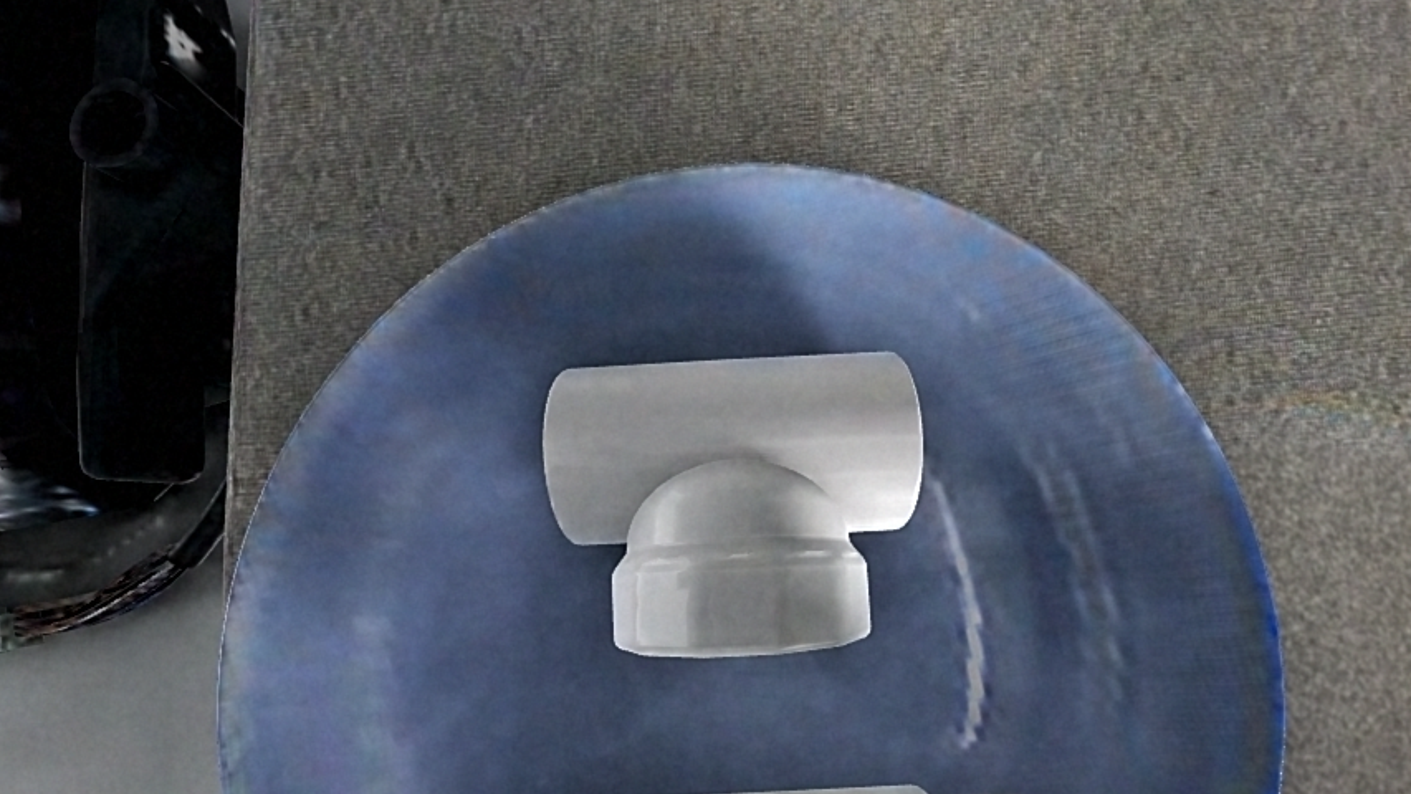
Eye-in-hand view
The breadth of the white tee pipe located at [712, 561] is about 0.06 m.
